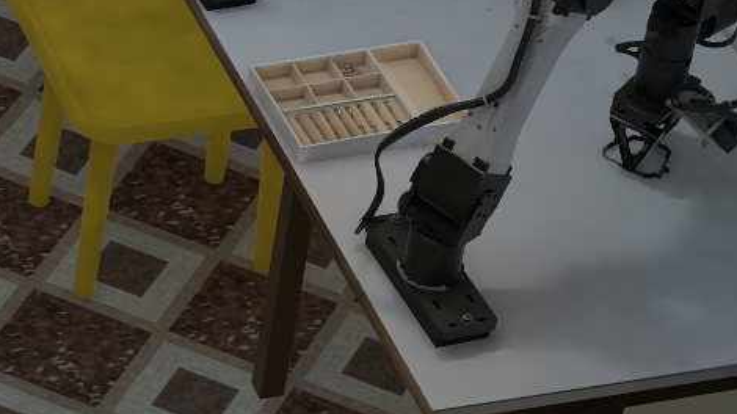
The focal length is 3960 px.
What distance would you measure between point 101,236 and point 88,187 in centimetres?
8.1

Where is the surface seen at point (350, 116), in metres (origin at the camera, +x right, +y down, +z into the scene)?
(-0.020, -0.101, 4.454)

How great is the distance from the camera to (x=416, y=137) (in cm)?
445.3

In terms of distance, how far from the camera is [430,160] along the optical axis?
417.9 centimetres

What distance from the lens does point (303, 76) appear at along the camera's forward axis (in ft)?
14.857

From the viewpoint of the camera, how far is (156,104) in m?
5.122

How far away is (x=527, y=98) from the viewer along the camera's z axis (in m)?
4.155

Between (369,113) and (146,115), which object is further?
(146,115)

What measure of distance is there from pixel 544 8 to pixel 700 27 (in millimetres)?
345

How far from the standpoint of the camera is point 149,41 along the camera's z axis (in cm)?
522.7

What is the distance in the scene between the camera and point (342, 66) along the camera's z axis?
14.923 ft

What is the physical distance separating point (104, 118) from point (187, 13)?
0.269 metres

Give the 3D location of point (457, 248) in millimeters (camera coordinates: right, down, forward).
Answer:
(93, 44, 4176)

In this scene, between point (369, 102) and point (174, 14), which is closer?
point (369, 102)

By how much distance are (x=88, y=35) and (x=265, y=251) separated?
0.411 meters

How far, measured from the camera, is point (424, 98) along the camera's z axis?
14.855 ft

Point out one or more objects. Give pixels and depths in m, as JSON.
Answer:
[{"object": "yellow stool", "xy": [115, 39], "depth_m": 5.219}, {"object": "jewelry tray", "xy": [303, 134], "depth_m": 4.419}]
